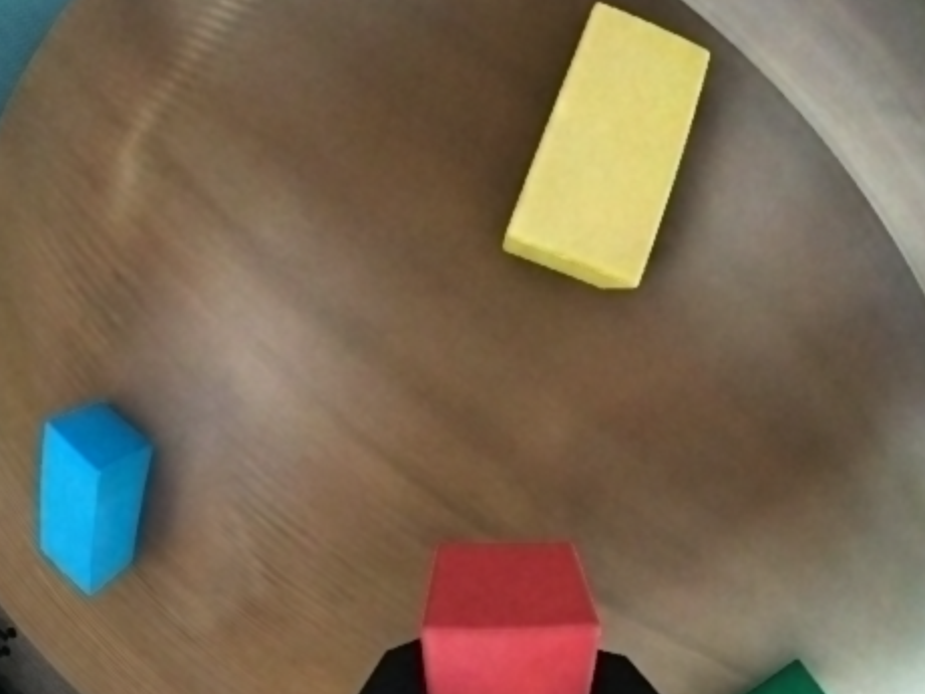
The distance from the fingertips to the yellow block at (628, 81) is 5in.
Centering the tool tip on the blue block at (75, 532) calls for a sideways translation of 6in left.
